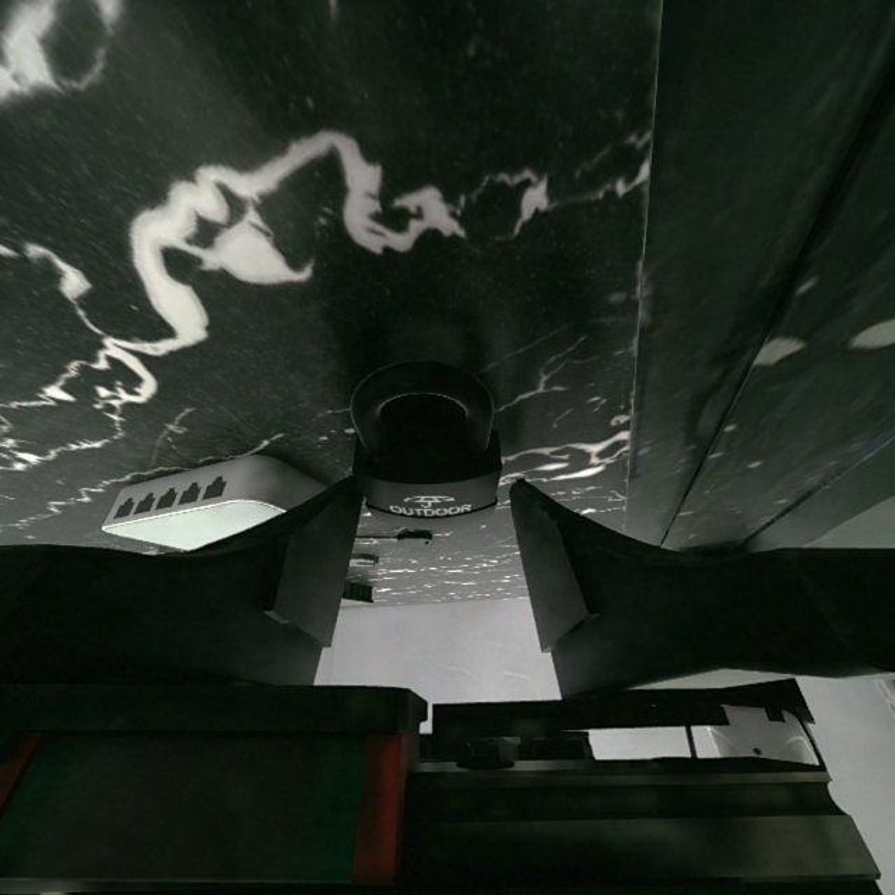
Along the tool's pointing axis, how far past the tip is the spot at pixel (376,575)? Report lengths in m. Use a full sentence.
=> The axial distance from the jaws to the spot at pixel (376,575) is 0.06 m.
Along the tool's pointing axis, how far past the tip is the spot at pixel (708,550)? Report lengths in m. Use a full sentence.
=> The axial distance from the jaws to the spot at pixel (708,550) is 0.05 m.
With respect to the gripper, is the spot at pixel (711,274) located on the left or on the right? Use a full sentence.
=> For alignment with the spot at pixel (711,274), the direction of travel is right.
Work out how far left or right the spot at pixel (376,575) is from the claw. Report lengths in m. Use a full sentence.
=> The left/right gap between the gripper fingers and the spot at pixel (376,575) measures 0.08 m to the left.
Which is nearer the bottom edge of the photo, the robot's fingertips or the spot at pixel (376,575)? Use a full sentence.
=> The spot at pixel (376,575) is closer to the bottom edge than the robot's fingertips.
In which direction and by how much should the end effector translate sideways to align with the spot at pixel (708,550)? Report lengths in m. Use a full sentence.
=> The left/right gap between the gripper fingers and the spot at pixel (708,550) measures 0.28 m to the right.
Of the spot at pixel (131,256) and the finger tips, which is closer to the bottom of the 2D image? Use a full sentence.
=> The finger tips are closer to the bottom edge than the spot at pixel (131,256).
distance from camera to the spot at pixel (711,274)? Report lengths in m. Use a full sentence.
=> The distance between the lens and the spot at pixel (711,274) is 0.08 m.
